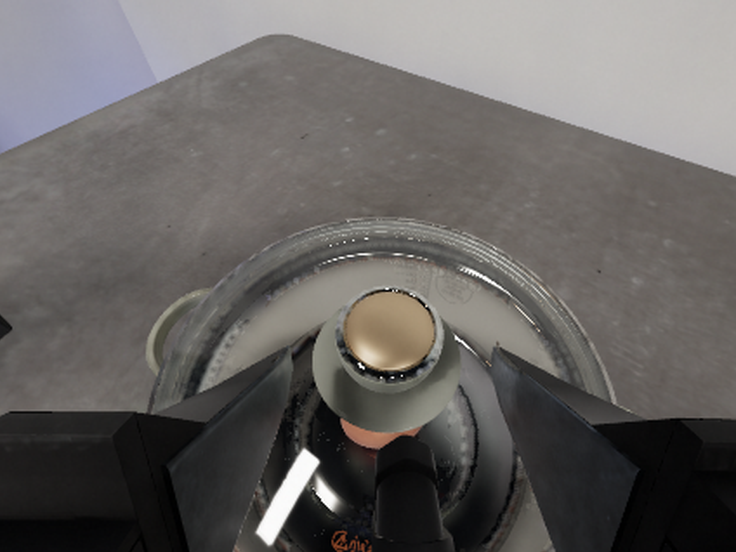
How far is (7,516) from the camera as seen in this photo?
60mm

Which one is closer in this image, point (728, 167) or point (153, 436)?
point (153, 436)

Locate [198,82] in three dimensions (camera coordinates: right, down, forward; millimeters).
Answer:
(-310, -355, 687)

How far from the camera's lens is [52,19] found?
3.412 ft

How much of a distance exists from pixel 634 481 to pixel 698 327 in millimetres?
408

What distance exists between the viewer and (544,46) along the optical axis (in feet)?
1.77

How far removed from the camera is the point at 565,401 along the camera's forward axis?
8.6cm

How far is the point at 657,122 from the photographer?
0.51 m

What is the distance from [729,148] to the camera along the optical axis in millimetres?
481

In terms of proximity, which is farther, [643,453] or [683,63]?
[683,63]

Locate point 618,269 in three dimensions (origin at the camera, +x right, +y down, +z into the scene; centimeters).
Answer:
(28.6, -0.6, 39.8)

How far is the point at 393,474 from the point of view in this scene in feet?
0.16

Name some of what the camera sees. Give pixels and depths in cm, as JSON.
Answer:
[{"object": "green pot", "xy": [153, 363], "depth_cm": 21.4}]

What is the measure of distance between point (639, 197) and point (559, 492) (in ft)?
1.72

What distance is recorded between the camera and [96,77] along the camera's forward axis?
3.847 ft

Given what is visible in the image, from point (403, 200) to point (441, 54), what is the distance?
0.34 m

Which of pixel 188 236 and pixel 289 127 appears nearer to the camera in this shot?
pixel 188 236

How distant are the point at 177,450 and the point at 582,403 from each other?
91mm
